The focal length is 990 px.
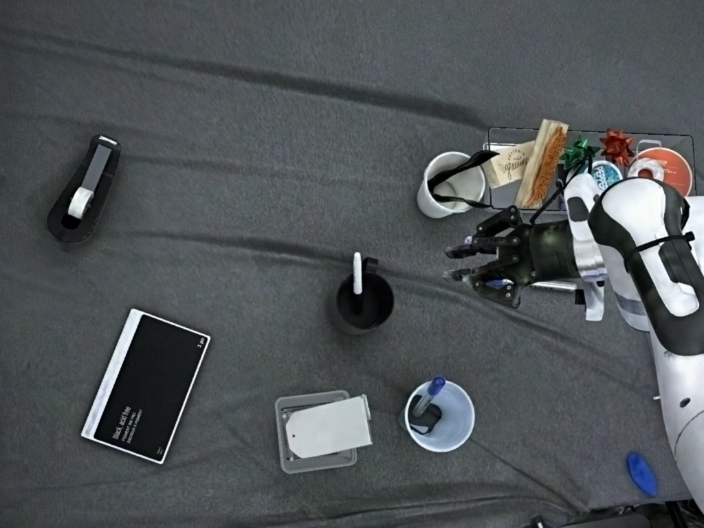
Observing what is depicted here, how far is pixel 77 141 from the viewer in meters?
1.450

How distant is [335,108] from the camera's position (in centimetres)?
152.0

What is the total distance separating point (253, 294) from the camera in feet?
4.769

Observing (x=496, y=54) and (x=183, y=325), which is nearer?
(x=183, y=325)

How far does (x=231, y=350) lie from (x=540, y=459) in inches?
19.34

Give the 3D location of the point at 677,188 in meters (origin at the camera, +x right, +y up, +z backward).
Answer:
(0.504, 0.118, -1.527)

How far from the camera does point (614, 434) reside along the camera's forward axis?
1.509 metres

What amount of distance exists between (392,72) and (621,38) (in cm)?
39.0

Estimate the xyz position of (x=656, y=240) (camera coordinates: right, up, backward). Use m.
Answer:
(0.302, 0.023, -0.976)

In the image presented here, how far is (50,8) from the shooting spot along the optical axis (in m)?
1.476

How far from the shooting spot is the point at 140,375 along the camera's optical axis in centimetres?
139.6

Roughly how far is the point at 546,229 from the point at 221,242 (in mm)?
497

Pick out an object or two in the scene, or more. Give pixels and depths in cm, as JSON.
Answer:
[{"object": "black tape dispenser", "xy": [97, 170], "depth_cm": 139.2}]

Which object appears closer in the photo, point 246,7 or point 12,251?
point 12,251

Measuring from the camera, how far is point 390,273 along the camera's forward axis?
1.489 metres

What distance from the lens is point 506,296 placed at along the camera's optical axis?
121.9cm

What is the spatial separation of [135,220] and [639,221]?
0.750 meters
